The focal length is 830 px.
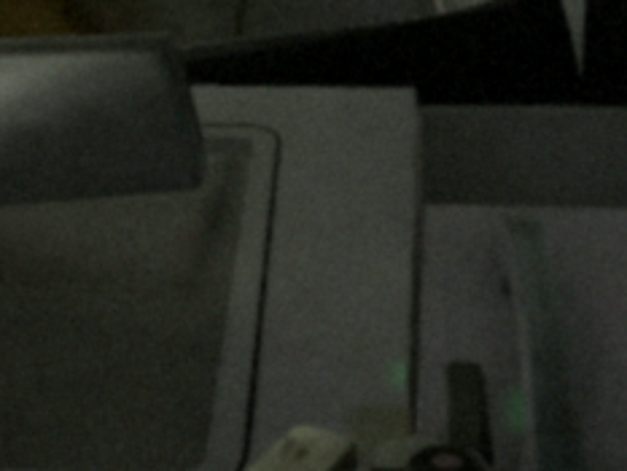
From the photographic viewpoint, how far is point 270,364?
0.254 meters

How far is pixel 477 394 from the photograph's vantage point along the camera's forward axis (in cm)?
14.4

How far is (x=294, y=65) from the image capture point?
1.494 feet

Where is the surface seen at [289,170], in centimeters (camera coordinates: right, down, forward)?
(-1.0, -2.7, 34.8)

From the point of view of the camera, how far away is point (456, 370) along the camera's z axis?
15.5 cm

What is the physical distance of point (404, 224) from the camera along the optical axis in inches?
12.23

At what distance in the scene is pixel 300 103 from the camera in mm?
400

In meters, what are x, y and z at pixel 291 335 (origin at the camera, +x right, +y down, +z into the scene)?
(-0.006, 0.031, 0.264)

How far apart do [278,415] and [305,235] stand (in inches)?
3.46

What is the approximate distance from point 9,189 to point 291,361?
111 millimetres

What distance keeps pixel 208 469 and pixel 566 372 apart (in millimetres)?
96

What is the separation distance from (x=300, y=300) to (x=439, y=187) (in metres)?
0.173

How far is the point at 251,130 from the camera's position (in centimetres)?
37.9

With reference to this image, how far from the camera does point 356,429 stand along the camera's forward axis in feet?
0.754

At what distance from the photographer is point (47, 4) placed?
0.890m

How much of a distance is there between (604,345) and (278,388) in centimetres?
10.0

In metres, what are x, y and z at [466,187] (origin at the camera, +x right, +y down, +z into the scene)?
(0.081, -0.025, 0.427)
